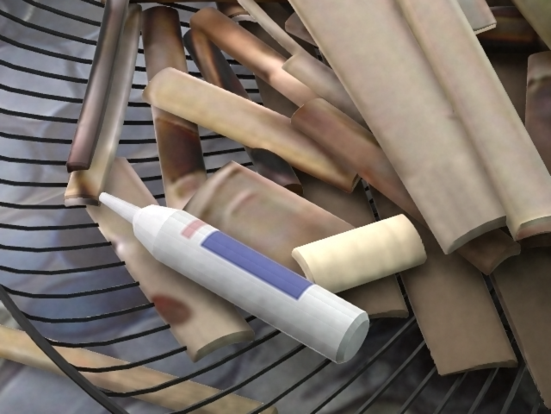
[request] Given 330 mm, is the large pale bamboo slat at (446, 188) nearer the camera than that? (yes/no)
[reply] no
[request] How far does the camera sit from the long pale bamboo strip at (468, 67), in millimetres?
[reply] 505 mm
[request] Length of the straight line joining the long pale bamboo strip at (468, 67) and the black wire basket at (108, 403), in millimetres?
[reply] 180 mm
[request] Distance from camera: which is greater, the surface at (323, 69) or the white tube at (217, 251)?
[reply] the surface at (323, 69)
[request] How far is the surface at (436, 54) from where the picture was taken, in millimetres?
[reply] 511 mm
